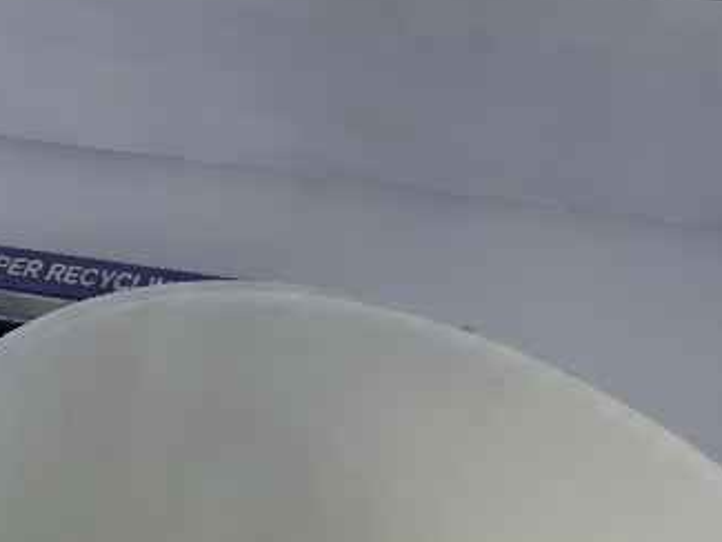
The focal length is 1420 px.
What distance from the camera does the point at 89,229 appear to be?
59.7cm

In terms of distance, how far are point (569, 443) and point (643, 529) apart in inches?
0.42

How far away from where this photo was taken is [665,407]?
516 millimetres

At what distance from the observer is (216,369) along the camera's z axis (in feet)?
0.426

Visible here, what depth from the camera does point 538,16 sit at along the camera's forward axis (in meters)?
0.570

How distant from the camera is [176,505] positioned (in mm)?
137

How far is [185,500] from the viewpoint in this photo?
0.449 feet

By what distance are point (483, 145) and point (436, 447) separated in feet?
1.553

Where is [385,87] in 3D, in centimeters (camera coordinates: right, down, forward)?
(0.9, -7.6, 60.1)

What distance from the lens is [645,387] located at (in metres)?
0.524

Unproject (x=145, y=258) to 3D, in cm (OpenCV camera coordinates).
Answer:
(-8.9, -0.5, 58.1)

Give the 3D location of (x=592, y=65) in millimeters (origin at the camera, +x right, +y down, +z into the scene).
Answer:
(89, -80, 577)

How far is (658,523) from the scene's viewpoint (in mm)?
137

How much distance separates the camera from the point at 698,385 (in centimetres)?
52.6
